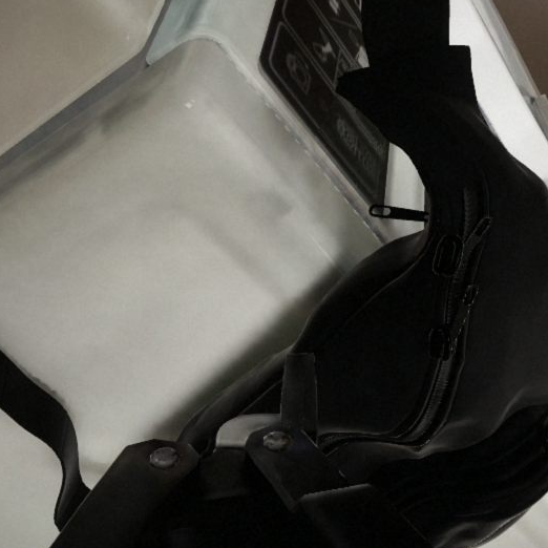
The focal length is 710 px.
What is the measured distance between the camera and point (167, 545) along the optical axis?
116 mm

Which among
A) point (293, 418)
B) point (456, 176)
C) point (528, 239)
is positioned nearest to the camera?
point (293, 418)

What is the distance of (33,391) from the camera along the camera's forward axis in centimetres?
36.2

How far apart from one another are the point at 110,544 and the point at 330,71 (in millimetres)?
293

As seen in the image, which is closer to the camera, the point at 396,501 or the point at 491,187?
the point at 491,187

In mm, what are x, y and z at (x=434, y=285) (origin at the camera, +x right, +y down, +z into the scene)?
(57, 4, 248)

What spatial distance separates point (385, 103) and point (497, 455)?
158 mm

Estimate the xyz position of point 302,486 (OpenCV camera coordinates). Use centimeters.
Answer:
(0.4, 3.2, 10.7)

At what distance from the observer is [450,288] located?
247 mm

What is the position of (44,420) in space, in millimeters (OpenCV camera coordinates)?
(-114, 73, 354)

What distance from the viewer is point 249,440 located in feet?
0.40

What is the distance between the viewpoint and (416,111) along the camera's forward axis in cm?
24.2

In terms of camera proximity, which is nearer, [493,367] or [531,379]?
[493,367]

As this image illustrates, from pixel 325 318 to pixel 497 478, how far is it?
99mm

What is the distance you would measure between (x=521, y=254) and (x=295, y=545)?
0.19m

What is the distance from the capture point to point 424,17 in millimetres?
266

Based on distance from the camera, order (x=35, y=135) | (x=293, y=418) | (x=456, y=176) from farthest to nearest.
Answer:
(x=35, y=135) → (x=456, y=176) → (x=293, y=418)

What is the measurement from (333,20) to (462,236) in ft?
0.58

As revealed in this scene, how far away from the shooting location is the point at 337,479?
109mm

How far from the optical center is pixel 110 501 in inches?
4.05

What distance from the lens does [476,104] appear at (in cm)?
26.4

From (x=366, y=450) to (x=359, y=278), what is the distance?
0.10 m

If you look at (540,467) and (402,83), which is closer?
(402,83)
